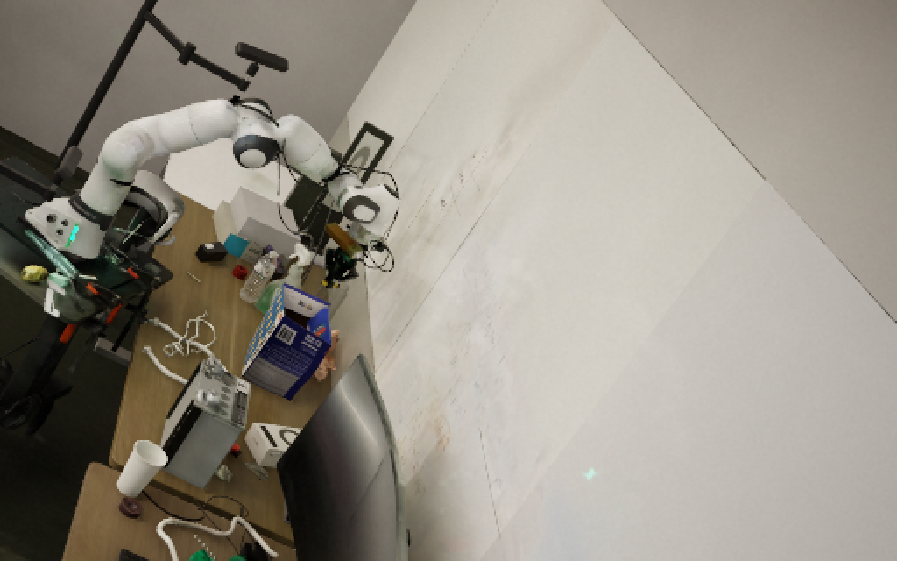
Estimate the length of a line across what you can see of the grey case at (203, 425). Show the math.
Physical size ≈ 30.3 cm
Opposite edges: (173, 474), (235, 375)
Size in the image = √((235 − 173)² + (474 − 375)²) = 117 px
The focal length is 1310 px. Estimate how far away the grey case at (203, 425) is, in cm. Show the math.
Distance = focal length × physical size / size in the image = 1310 × 30.3 / 117 = 339.3 cm
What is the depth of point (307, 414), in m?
3.885
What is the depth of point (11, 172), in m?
3.375
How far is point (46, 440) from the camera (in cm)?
414.9
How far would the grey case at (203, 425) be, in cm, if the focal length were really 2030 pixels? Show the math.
Distance = focal length × physical size / size in the image = 2030 × 30.3 / 117 = 525.7 cm
